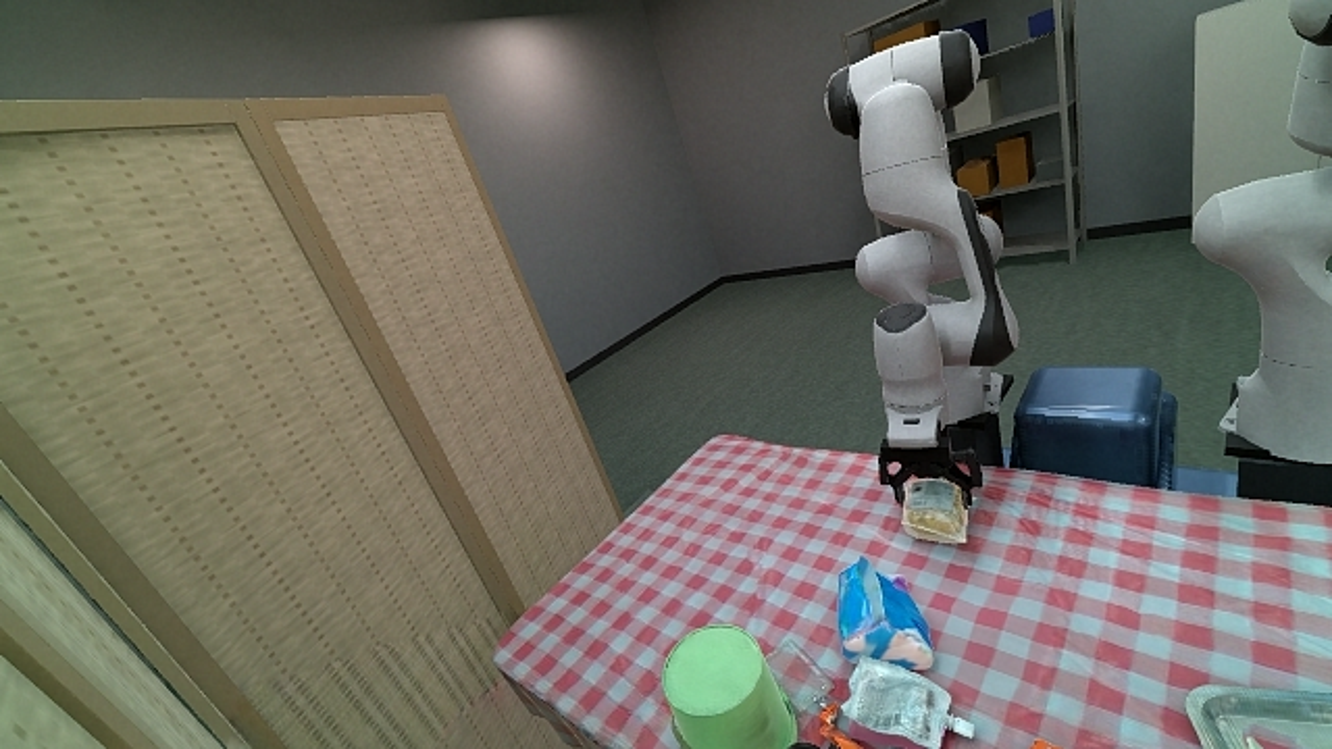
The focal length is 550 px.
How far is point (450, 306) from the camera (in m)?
1.222
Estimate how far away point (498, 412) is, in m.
1.306
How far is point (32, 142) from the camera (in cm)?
66.4
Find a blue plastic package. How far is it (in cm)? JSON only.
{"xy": [864, 602], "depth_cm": 72.3}
